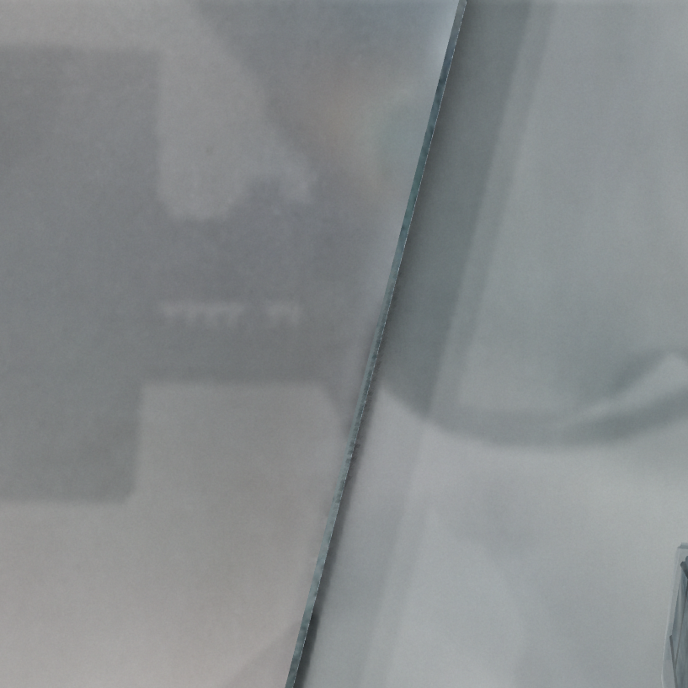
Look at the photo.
Question: Where does the surface at (x=647, y=303) sit, left or right, with respect to the gripper? Return JSON.
Answer: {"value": "right"}

Question: Sighting down the gripper, is the surface at (x=263, y=609) within 0.01 m of that line? Return JSON.
Answer: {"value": false}

Question: Still short of the surface at (x=263, y=609) after the jaws advance 0.02 m straight ahead? Return JSON.
Answer: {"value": true}

Question: Report the distance the surface at (x=647, y=303) lies ahead of the fingertips along the gripper's heading. Answer in meters. Roughly is fine. Return JSON.
Answer: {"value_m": 0.09}

